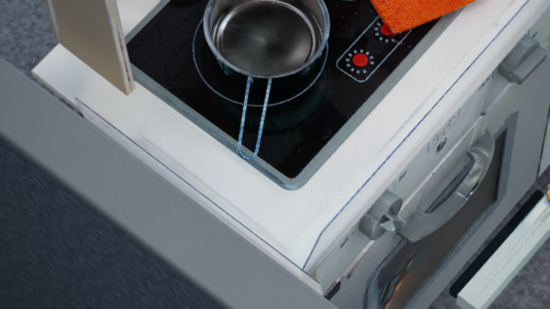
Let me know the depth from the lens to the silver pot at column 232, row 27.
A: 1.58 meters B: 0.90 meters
A

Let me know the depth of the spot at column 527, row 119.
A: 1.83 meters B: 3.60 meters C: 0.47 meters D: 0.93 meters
A

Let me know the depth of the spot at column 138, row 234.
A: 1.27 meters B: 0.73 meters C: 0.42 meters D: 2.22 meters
A

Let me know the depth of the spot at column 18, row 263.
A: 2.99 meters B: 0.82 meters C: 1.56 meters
C

